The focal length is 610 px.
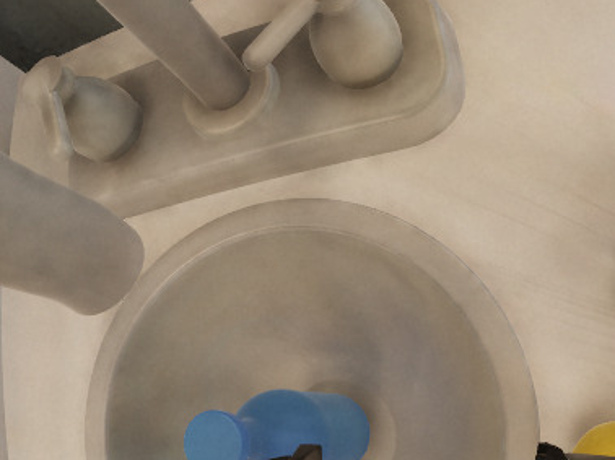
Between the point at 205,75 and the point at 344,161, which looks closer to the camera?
the point at 205,75

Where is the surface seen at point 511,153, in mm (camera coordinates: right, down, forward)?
(65, -26, 189)

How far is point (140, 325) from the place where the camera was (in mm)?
217

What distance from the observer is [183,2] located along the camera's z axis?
6.33 inches

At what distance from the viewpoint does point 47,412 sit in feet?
0.723

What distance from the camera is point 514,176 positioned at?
186 mm

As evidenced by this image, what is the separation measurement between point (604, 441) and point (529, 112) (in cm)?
10.9

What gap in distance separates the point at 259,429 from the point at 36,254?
3.61 inches

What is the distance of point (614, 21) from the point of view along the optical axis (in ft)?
0.625

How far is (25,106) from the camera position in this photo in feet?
0.896

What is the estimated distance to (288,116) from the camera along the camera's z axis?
20.3 centimetres

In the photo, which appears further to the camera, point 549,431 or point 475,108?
point 475,108

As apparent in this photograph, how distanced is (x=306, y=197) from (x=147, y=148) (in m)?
0.063

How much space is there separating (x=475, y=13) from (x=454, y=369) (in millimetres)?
129

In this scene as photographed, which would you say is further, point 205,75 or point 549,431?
point 205,75

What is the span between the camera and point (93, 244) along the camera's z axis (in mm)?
101

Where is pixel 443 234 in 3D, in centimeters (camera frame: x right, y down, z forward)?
(4.2, 0.1, 18.8)
